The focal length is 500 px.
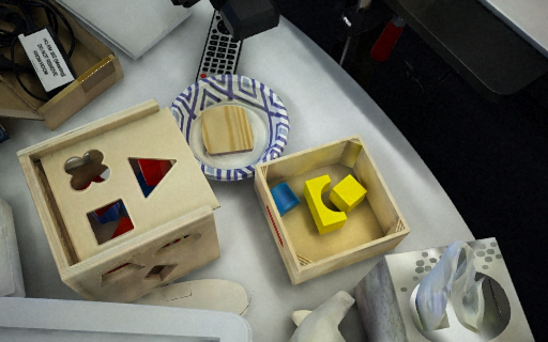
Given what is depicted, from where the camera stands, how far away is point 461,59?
1.772 ft

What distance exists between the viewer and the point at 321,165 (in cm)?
62.6

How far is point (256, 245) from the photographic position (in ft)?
1.930

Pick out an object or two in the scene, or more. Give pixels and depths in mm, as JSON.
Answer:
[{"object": "wooden block", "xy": [226, 125], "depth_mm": 645}, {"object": "tissue", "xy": [451, 263], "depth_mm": 381}, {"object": "power adapter", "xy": [49, 58], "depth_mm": 649}, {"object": "wooden shape sorter cube", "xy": [180, 212], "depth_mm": 463}]

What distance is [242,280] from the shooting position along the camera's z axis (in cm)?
56.9

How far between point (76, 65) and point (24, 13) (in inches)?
4.30

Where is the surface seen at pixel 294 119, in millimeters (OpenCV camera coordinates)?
(28, -70, 669)

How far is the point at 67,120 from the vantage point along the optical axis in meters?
0.648

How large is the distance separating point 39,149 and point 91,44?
257mm

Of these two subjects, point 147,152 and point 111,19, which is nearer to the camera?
point 147,152

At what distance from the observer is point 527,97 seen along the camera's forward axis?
5.154ft

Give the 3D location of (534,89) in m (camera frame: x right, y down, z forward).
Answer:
(0.814, -0.256, 1.559)

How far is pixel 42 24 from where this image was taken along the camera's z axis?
0.712m

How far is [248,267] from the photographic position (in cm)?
57.6

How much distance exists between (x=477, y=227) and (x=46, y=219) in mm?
1267

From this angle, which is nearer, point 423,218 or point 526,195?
point 423,218

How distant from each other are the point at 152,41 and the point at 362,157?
338mm

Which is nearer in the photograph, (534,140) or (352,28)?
(352,28)
